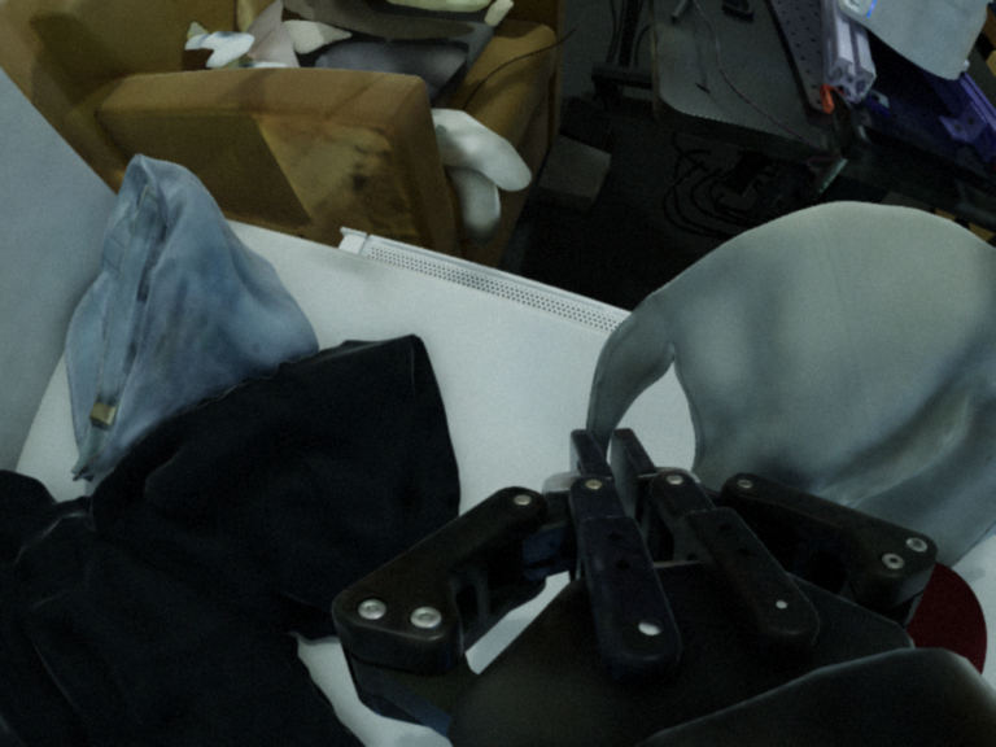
**Question:** Determine the vertical component, in the gripper camera image, of the blue grey clothing @ [182, 298]'s offset from the gripper's pointing line.
A) up 5 centimeters
B) down 5 centimeters
**Answer:** A)

**Question:** State the lateral offset of the blue grey clothing @ [182, 298] with respect to the gripper tips.
A) right 18 centimeters
B) left 18 centimeters
**Answer:** B)

**Question:** How far ahead of your fingertips is the blue grey clothing @ [182, 298], counting only the way the gripper faces?
A) 6 centimeters
B) 5 centimeters
**Answer:** B)

